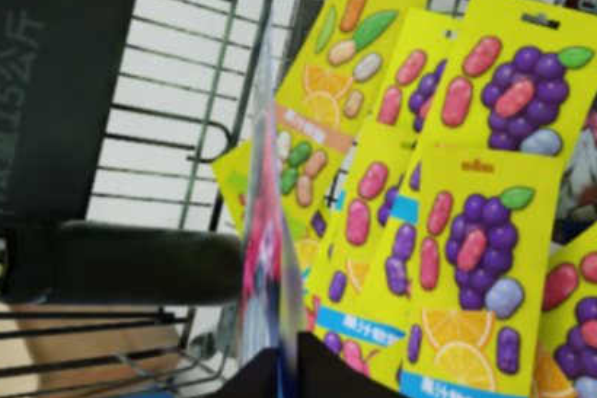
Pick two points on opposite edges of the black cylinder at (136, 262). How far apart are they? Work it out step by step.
Actual size ≈ 6.6 cm
Opposite edges: (136, 224), (136, 306)
Apparent size = 306 − 224 = 82 px
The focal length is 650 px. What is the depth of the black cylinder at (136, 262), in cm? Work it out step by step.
Distance from the camera = focal length × actual size / apparent size = 650 × 6.6 / 82 = 52.3 cm
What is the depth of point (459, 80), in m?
0.427
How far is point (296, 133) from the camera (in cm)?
54.6
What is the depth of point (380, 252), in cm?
45.4
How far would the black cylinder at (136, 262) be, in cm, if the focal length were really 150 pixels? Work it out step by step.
Distance from the camera = focal length × actual size / apparent size = 150 × 6.6 / 82 = 12.1 cm
